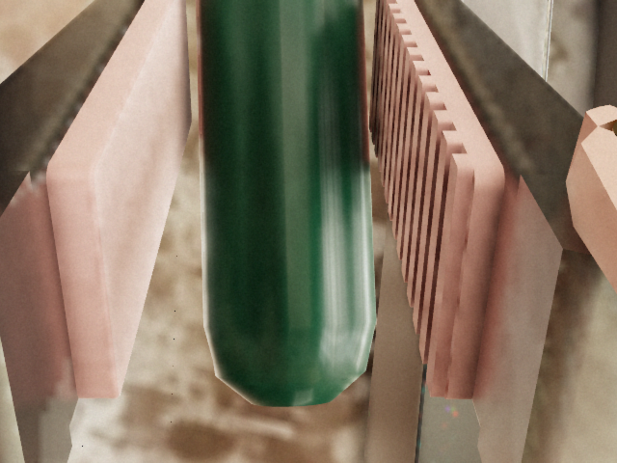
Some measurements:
the spot at (x=397, y=220) vs the spot at (x=187, y=237) closest = the spot at (x=397, y=220)
proximity winner the spot at (x=300, y=417) vs the spot at (x=213, y=278) = the spot at (x=213, y=278)
depth to the spot at (x=241, y=403) = 18.2 centimetres
